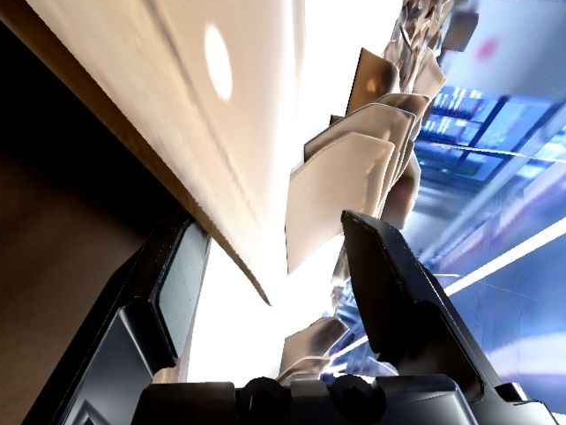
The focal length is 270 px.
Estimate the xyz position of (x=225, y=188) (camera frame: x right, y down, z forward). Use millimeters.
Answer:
(-21, -9, 102)

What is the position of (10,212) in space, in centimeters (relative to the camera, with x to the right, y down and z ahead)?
(-7.5, 0.0, 7.7)

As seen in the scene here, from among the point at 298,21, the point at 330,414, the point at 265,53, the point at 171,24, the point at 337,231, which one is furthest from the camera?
the point at 337,231

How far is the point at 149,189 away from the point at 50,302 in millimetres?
62

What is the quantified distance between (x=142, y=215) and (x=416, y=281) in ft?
0.424

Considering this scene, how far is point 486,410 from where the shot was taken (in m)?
0.040

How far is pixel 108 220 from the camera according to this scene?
116mm

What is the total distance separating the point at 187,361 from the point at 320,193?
0.416m

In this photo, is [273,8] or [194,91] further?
[273,8]

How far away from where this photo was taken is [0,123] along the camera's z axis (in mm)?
70

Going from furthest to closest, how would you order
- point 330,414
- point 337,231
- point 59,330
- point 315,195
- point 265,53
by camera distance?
point 337,231
point 315,195
point 265,53
point 59,330
point 330,414

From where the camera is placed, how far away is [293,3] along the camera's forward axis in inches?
9.96

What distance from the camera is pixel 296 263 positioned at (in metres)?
0.684

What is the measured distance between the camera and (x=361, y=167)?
0.604 meters

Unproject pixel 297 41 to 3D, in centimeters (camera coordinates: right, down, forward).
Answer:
(1.6, -17.6, 29.0)

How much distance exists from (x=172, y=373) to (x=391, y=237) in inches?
8.67

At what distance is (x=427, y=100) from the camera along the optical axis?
57.3cm

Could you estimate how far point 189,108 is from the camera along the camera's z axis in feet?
0.250

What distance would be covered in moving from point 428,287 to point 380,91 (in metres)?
0.853

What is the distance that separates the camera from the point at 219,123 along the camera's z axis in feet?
0.328

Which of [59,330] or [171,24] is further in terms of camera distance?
[59,330]

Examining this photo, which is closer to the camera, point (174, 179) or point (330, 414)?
point (330, 414)

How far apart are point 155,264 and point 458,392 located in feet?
0.196
